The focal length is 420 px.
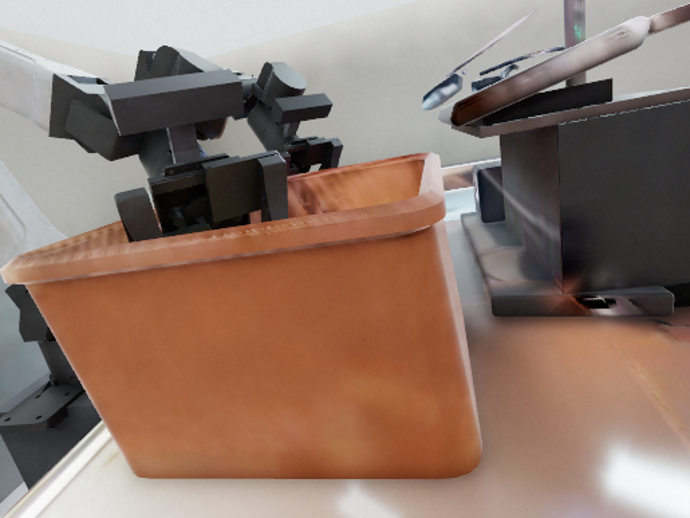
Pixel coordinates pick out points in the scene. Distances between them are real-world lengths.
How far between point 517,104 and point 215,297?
1.064ft

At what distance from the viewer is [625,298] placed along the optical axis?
40.9cm

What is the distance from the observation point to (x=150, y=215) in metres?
0.29

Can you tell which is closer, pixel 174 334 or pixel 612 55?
pixel 174 334

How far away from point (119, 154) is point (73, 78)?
0.09 metres

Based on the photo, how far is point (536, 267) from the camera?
0.51m

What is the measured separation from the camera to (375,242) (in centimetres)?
22.3

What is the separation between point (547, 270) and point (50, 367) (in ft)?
1.92

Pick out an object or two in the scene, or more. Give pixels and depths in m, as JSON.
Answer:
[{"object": "checkout machine", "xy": [626, 200], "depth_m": 0.395}, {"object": "basket", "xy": [331, 325], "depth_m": 0.246}]

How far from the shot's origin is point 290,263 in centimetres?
23.7

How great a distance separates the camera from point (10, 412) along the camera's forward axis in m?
0.45

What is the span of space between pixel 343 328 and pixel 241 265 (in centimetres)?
7.0

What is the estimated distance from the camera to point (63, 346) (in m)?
0.29

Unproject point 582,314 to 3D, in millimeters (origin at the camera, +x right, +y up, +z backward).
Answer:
(236, -56, -428)

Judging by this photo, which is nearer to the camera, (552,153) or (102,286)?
(102,286)

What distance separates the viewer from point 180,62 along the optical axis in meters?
0.34

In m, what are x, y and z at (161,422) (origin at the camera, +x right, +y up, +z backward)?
(-0.132, -0.117, -0.296)

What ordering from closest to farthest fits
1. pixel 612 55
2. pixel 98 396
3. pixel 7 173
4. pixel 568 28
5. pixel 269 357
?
pixel 269 357, pixel 98 396, pixel 612 55, pixel 7 173, pixel 568 28
